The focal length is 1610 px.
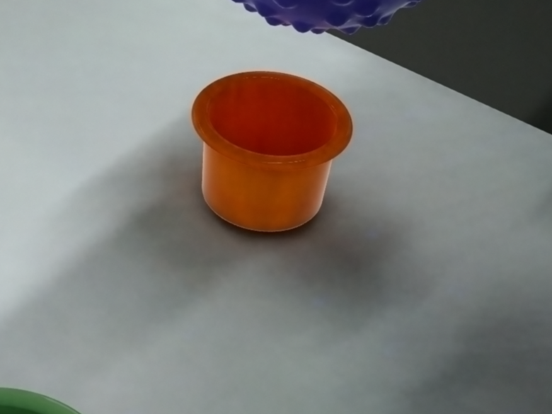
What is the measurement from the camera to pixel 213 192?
0.521 m

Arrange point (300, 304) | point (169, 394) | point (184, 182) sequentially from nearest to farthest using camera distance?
1. point (169, 394)
2. point (300, 304)
3. point (184, 182)

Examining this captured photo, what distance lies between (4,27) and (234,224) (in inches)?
5.48

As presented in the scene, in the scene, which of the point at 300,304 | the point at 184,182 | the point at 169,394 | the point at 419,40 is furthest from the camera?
the point at 419,40

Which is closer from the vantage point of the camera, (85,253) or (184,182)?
(85,253)

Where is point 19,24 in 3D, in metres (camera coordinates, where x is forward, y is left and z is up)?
(0.604, 0.096, 0.069)

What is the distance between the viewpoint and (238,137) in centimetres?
54.3

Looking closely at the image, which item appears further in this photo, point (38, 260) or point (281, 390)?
point (38, 260)

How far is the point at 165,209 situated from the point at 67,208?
3.2cm

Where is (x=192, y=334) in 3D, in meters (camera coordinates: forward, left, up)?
(0.484, 0.025, -0.038)

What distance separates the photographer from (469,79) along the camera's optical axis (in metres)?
1.723

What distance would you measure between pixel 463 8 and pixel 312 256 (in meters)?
1.355

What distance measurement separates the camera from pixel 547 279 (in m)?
0.523

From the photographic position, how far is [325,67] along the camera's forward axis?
604mm

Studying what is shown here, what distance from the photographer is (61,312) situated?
48.5 centimetres

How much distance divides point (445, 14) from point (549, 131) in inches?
8.94

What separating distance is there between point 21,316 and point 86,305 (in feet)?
0.066

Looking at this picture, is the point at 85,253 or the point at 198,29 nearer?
the point at 85,253

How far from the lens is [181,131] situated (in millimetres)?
563

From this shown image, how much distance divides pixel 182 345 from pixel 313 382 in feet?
0.133

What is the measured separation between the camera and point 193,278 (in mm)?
503

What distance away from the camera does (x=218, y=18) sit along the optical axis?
0.622m

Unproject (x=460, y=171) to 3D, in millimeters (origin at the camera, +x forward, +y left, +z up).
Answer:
(563, -64, 12)
